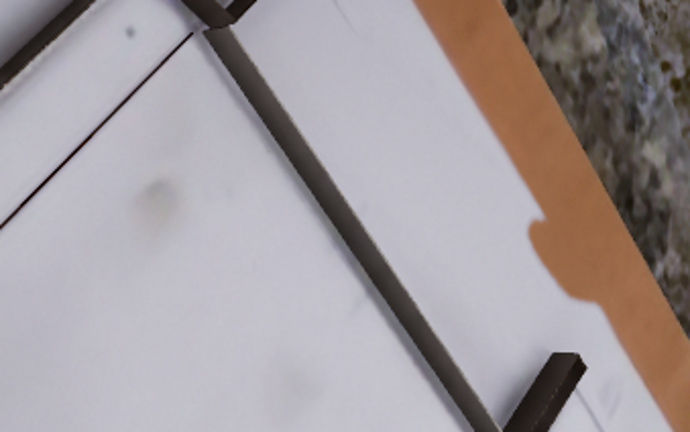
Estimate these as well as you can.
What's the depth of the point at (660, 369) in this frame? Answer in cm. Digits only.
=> 42.9
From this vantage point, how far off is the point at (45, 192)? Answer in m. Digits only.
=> 0.294
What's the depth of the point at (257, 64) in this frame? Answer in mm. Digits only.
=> 331
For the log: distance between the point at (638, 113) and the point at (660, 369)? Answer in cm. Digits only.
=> 7.9
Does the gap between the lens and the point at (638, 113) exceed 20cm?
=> Yes.
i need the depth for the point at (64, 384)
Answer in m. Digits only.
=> 0.295
